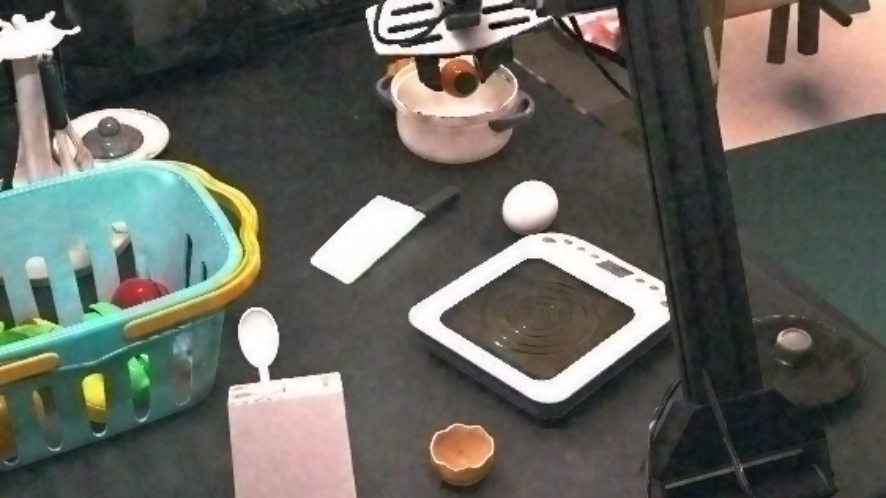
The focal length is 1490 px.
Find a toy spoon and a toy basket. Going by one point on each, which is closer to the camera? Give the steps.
Toy spoon: at (251, 330), depth ≈ 96.8 cm
Toy basket: at (71, 210), depth ≈ 110.8 cm
Depths: 96.8 < 110.8
Closer to the camera: toy spoon
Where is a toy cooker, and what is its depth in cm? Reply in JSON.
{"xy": [557, 292], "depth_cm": 116.2}
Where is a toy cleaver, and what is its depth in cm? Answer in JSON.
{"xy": [366, 240], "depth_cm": 125.6}
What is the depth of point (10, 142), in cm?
137.6
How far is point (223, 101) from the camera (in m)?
1.450
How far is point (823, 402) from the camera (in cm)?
109.5
